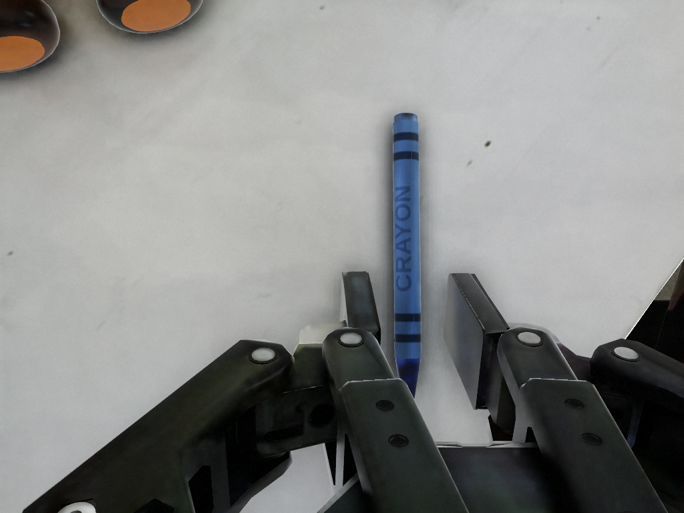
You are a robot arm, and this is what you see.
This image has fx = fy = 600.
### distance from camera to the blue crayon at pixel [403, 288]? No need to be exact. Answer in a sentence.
By my estimate, the blue crayon at pixel [403, 288] is 7in from the camera.

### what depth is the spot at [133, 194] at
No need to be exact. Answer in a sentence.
The scene depth at the spot at [133, 194] is 7in.

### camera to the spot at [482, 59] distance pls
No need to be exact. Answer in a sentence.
Seen from the camera, the spot at [482, 59] lies at a depth of 8in.

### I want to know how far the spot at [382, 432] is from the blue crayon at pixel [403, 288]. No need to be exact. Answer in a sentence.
In the real scene, the spot at [382, 432] and the blue crayon at pixel [403, 288] are separated by 3in, point to point.

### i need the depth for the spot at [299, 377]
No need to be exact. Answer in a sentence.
Looking through the camera, the spot at [299, 377] is about 5in away.

